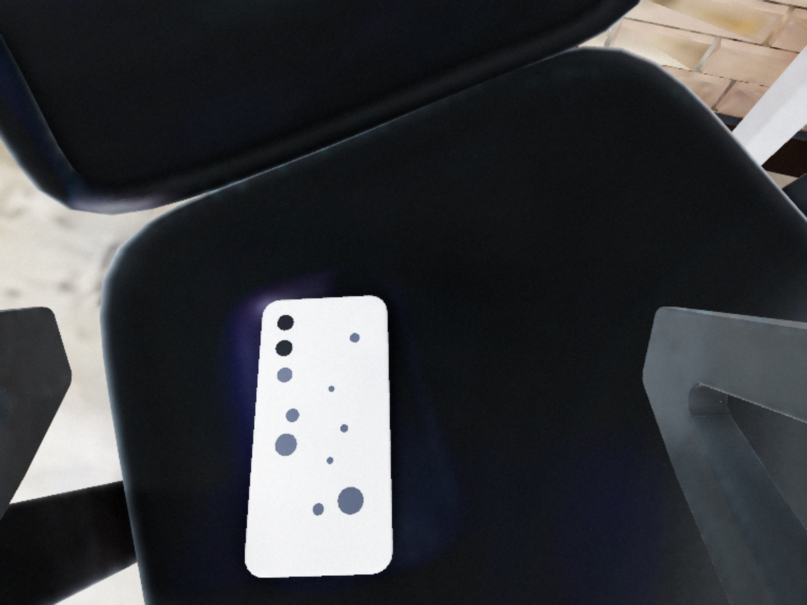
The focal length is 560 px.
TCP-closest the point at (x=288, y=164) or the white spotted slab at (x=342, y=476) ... the white spotted slab
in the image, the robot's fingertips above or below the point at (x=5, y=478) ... above
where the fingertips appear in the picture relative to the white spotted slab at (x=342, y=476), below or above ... above
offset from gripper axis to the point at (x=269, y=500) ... 0.067 metres left; 0.188 metres down
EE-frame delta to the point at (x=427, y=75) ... 0.026 metres right; 0.021 metres up; 0.390 metres forward
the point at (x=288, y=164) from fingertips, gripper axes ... 0.082 metres left; 0.042 metres down; 0.357 metres forward
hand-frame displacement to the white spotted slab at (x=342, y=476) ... 0.027 metres left; 0.178 metres down; 0.162 metres forward
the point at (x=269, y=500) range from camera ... 0.313 metres
